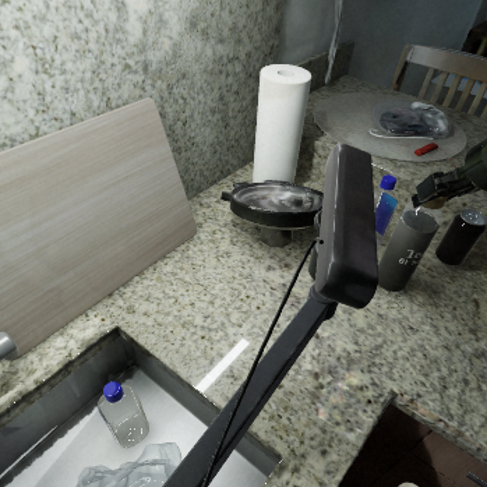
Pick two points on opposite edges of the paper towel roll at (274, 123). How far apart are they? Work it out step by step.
Real size ≈ 10.9 cm
Edges: (257, 122), (302, 125)
Apparent size = √((302 − 257)² + (125 − 122)²) = 45 px
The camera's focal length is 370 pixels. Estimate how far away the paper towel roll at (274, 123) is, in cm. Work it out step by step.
Distance from the camera = focal length × real size / apparent size = 370 × 10.9 / 45 = 89.6 cm
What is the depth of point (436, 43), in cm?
203.4
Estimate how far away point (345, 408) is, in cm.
62.2
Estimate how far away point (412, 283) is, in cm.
82.3
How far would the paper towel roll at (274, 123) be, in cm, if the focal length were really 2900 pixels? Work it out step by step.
Distance from the camera = focal length × real size / apparent size = 2900 × 10.9 / 45 = 702.4 cm
